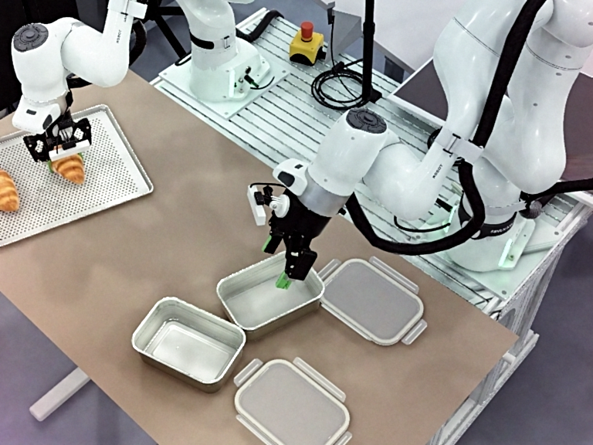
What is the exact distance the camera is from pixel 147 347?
1.575 m

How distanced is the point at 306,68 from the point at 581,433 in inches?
51.32

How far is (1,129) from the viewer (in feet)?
6.363

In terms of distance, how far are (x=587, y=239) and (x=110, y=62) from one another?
6.224 feet

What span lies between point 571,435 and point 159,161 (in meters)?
1.437

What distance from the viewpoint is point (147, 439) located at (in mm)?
2407

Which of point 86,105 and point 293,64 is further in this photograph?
point 293,64

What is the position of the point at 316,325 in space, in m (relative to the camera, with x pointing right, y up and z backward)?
(0.039, -0.196, -1.614)

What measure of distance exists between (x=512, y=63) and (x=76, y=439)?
1699 mm

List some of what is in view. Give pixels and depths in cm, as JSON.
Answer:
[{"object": "translucent plastic lid", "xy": [313, 416], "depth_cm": 148.2}, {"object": "silver perforated metal tray", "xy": [111, 123], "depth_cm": 195.4}, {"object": "emergency stop button", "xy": [309, 43], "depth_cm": 225.7}]

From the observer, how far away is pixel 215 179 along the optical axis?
1851mm

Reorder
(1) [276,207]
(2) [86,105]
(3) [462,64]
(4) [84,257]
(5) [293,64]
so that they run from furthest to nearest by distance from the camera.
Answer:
1. (5) [293,64]
2. (2) [86,105]
3. (4) [84,257]
4. (1) [276,207]
5. (3) [462,64]

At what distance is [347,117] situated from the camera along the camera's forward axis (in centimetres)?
136.0

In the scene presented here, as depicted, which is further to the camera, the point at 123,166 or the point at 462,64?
the point at 123,166

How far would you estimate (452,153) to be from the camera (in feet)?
4.476

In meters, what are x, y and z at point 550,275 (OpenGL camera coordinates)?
(0.643, -0.134, -2.150)

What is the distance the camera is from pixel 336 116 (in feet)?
7.099

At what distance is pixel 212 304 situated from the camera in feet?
5.385
